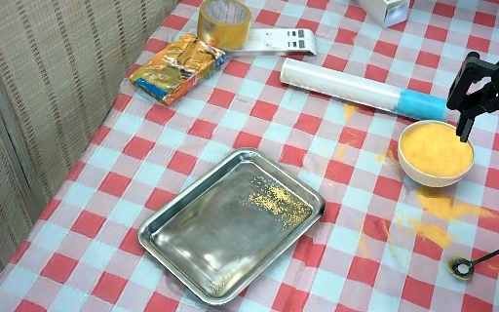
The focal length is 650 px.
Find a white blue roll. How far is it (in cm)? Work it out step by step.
Location: (350, 92)
Edge pixels: (281, 69), (449, 114)
Apparent size = sqrt((449 - 281)**2 + (114 - 69)**2) = 174 px
Actual size ~ 29.0 cm
Depth = focal length * actual size / apparent size = 650 * 29.0 / 174 = 108.3 cm
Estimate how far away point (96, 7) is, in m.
1.207
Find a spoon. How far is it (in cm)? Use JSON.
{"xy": [454, 269], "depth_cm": 91.8}
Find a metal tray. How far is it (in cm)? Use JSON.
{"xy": [236, 189], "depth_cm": 100.2}
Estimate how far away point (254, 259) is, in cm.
92.4
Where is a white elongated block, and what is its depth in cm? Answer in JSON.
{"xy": [290, 47], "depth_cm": 119.2}
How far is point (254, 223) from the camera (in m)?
0.963
